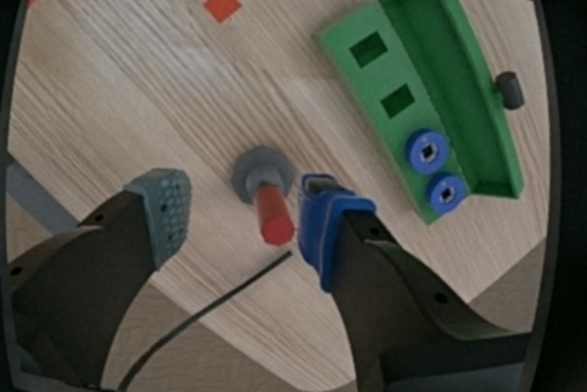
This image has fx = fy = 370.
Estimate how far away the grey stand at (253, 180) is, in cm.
27.5
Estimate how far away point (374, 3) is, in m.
0.20
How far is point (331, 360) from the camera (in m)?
0.38
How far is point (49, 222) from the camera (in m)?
0.83
